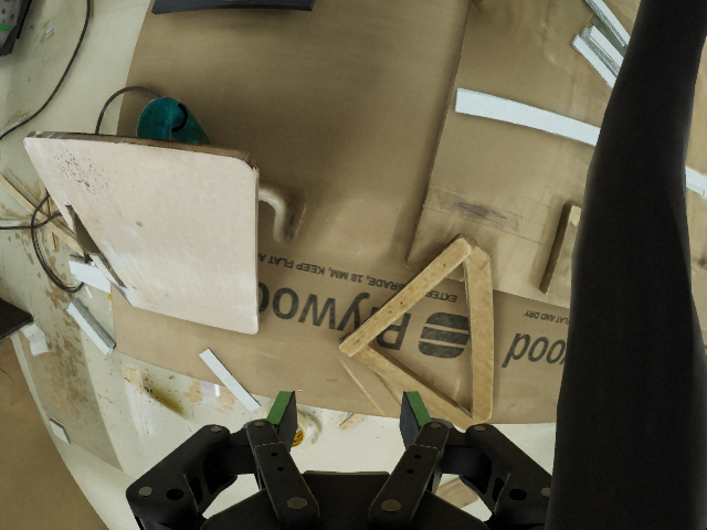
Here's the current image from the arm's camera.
[request] At what distance from the camera does the long white strip at [556, 124] appear, in cm? Tell me briefly.
[reply] Close to 34.4cm.
[request] From where this photo was taken, how far away is the wooden triangle at [455, 252], in cm? Tell me briefly.
[reply] Estimated at 36.5cm.
[request] i need the depth for pixel [394, 296]
Use cm. Tell me briefly.
[reply] About 39.8cm.
[request] How do pixel [442, 485] and pixel [482, 240] compare, which is closer to the camera? Answer in a sentence.
[reply] The nearer one is pixel [482, 240].
[request] Where along the depth axis is pixel [442, 157], counting from the camera, in cm? Answer in a sentence.
[reply] That's 37.1cm.
[request] Please estimate how far the wooden triangle at [455, 252] lies from pixel [442, 157]. Use cm. Tell me briefly.
[reply] Around 11.8cm, point to point.
[request] How far from the long white strip at [556, 124] is pixel [528, 214], in cm? Answer in a sentence.
[reply] I'd say 13.3cm.
[request] Any idea how far pixel [482, 240] is from pixel [518, 154], in cm? Tell me briefly.
[reply] Just about 12.6cm.
